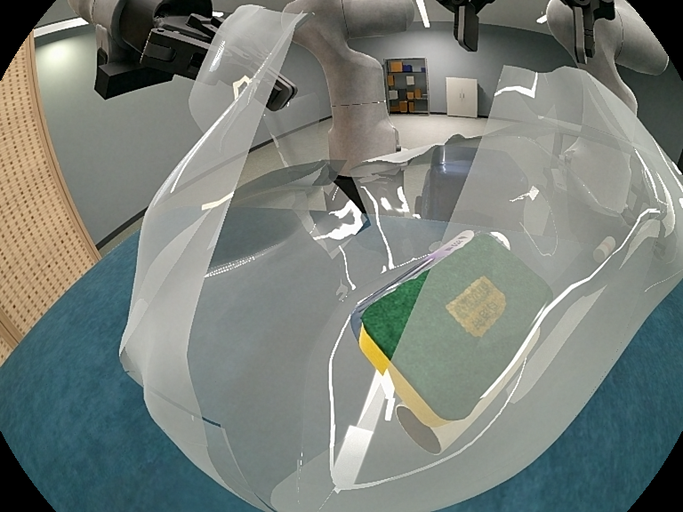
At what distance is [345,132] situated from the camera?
0.463 m

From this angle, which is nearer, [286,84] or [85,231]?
[286,84]

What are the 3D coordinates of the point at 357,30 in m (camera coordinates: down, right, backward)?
(-0.407, 0.028, -0.354)

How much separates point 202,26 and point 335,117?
372mm

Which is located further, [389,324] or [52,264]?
[52,264]

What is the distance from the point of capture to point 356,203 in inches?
20.97

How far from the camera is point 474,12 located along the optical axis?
132 mm

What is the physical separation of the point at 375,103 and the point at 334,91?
3.13 inches

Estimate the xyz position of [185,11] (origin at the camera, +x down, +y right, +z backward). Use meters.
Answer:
(-0.193, -0.123, -0.117)

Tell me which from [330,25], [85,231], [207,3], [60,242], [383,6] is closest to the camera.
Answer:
[207,3]

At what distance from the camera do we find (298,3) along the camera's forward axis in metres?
0.318

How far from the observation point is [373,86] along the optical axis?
1.342ft

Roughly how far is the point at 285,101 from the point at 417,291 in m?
0.152

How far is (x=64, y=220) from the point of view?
58.2 cm

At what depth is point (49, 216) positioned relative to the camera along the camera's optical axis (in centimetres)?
50.9

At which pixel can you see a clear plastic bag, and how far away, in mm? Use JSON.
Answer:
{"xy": [244, 307], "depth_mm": 168}

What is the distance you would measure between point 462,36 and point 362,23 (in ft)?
1.036

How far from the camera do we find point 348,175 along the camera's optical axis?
0.502 metres
